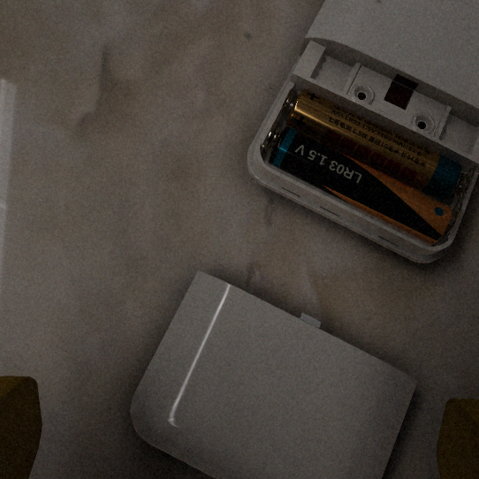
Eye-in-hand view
how long the battery at x=401, y=210 is, in centimeters?
4.3cm

Guess how far the white remote control at x=439, y=48 is from the lens. Measure in centimeters.
13.4cm

Taking depth into account, what's the distance between the battery at x=401, y=210 and the white remote control at x=439, y=48, in centimeters?
4.1cm

